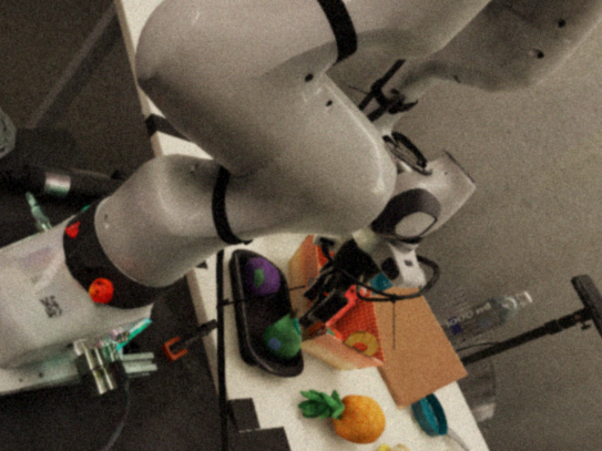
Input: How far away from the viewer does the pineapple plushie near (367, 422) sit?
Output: 90.6 cm
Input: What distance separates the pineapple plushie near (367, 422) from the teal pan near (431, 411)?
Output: 43.4 cm
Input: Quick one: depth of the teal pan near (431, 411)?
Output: 127.8 cm
